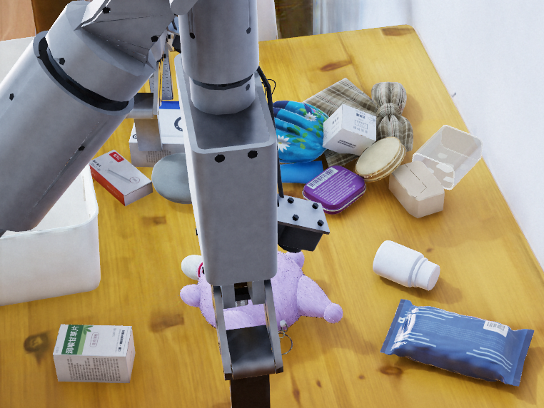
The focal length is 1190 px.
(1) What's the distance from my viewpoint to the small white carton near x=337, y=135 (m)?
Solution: 1.177
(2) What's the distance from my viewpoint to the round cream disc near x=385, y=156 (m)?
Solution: 1.152
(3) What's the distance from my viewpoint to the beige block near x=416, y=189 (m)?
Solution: 1.137
